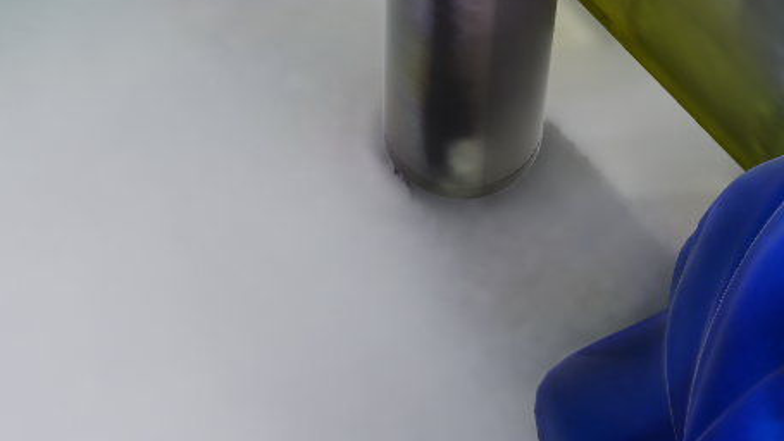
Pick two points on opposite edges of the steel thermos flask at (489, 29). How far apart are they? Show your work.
True size ≈ 6.7 cm
Edges: (384, 22), (552, 34)
Size in the image = √((552 - 384)² + (34 - 22)²) = 168 px
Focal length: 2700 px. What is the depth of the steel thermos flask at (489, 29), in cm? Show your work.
Depth = focal length · true size / size in the image = 2700 · 6.7 / 168 = 107.7 cm
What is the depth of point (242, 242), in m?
1.152
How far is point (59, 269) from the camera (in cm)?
115.1
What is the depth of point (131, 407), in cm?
111.4
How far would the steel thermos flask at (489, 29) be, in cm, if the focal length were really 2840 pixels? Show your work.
Depth = focal length · true size / size in the image = 2840 · 6.7 / 168 = 113.3 cm
